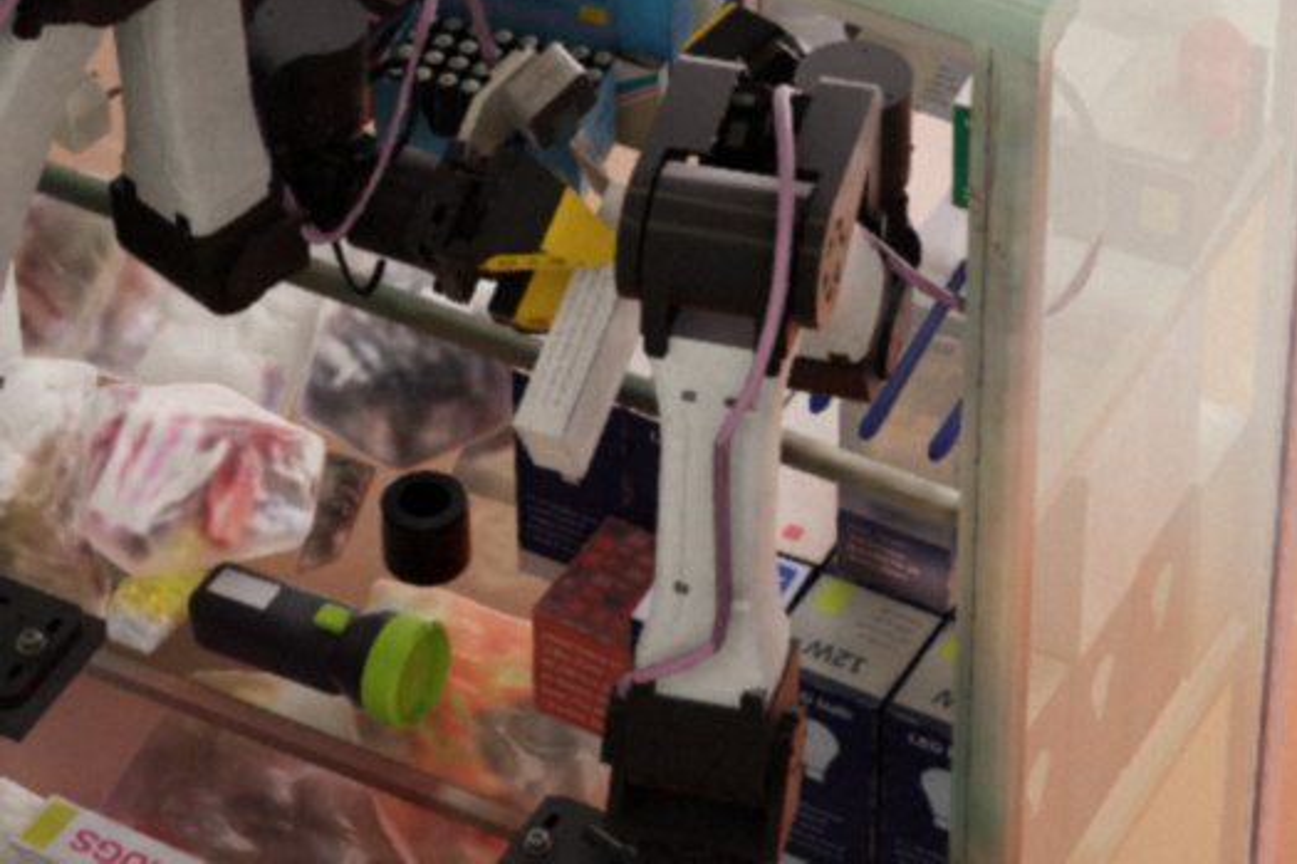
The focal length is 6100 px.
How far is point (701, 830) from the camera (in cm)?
278.3
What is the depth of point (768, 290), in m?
2.623
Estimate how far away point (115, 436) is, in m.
3.486
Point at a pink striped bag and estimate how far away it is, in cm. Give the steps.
Pixel: (164, 464)
Edge pixels: (82, 480), (321, 480)
Span in the image = 321 - 82 = 239 px
Physical span ≈ 13.6 cm
Depth = focal length × physical span / span in the image = 6100 × 13.6 / 239 = 347.1 cm
